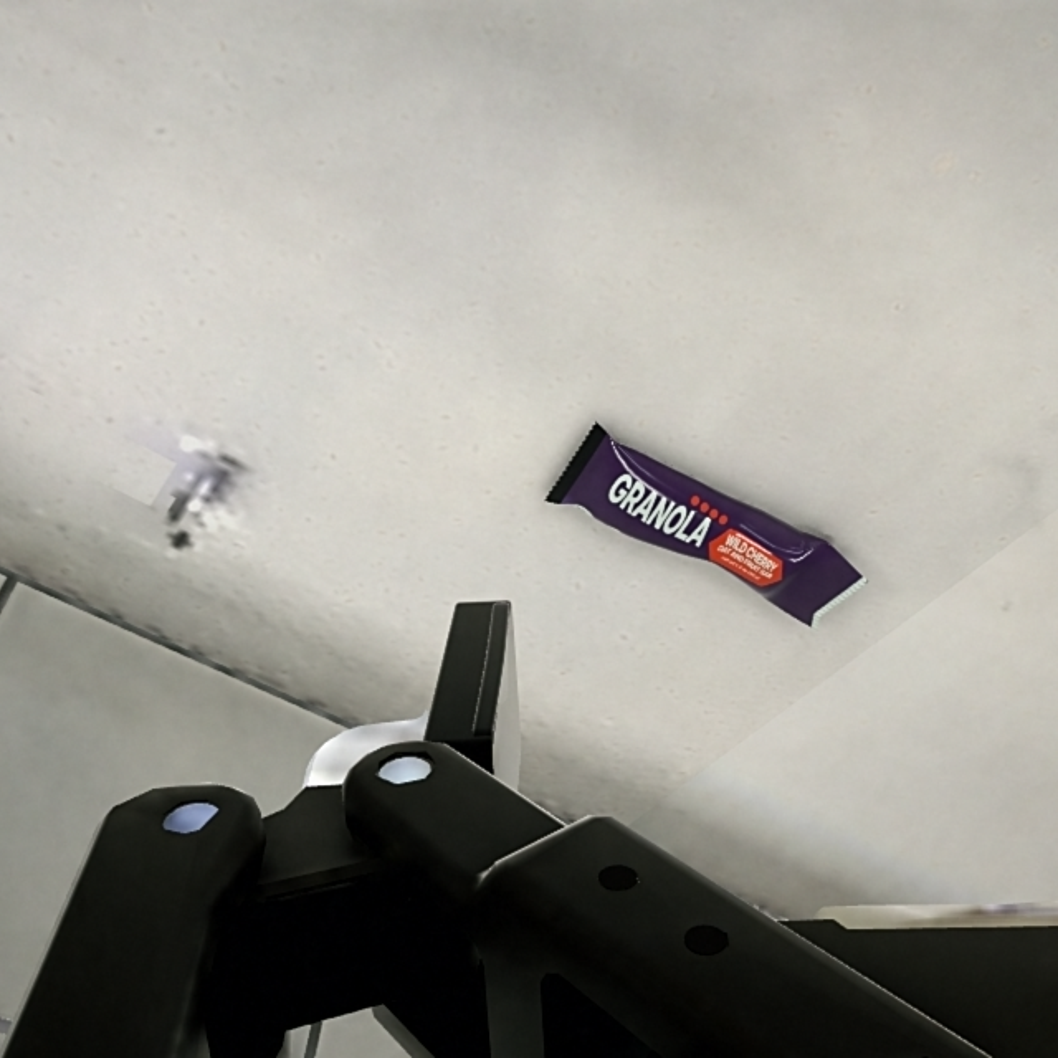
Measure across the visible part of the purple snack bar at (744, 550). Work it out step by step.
Physical size ≈ 13.5 cm
Edges: (570, 461), (841, 600)
Size in pixels = √((841 − 570)² + (600 − 461)²) = 305 px
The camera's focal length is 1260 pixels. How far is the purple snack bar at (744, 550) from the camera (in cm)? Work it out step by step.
Distance from the camera = focal length × physical size ÷ size in pixels = 1260 × 13.5 ÷ 305 = 55.8 cm
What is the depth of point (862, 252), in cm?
46.4
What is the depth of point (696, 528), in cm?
53.8
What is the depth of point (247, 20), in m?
0.419
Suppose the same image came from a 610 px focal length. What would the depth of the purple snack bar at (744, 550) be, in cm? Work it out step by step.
Distance from the camera = focal length × physical size ÷ size in pixels = 610 × 13.5 ÷ 305 = 27.0 cm
